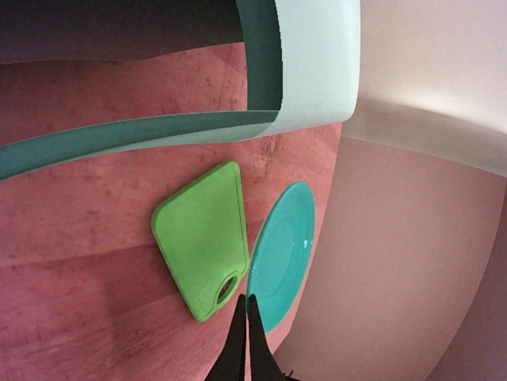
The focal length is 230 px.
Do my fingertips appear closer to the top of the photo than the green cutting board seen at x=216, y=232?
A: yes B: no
B: no
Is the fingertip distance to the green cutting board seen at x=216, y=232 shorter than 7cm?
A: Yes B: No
B: No
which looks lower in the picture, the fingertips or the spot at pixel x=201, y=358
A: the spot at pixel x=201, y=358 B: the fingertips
A: the spot at pixel x=201, y=358
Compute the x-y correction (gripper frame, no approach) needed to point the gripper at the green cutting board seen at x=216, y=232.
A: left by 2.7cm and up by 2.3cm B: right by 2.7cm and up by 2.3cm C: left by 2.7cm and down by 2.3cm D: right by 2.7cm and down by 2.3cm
C: left by 2.7cm and down by 2.3cm
